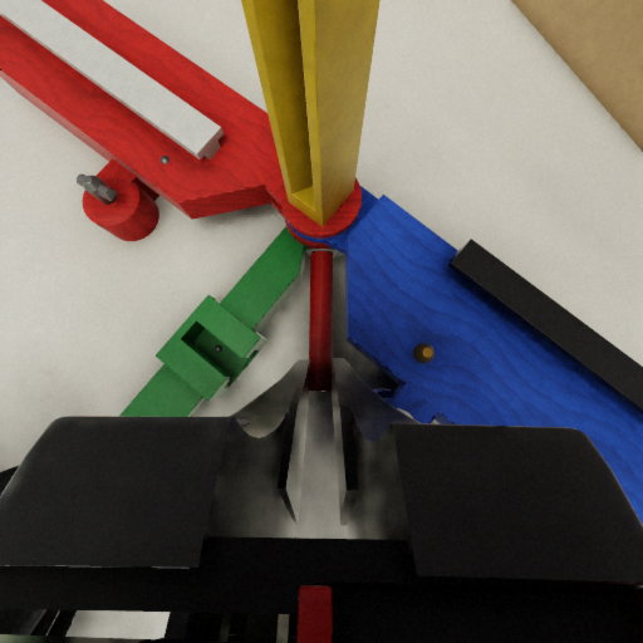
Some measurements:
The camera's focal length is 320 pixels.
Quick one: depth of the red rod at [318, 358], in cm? Somewhere near 14.5 cm.
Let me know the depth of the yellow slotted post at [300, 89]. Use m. The depth is 0.083 m.
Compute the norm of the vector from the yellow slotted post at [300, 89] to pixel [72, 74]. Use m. About 0.140 m apart.
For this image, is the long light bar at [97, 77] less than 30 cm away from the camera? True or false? True.
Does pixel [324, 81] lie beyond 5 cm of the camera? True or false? True.
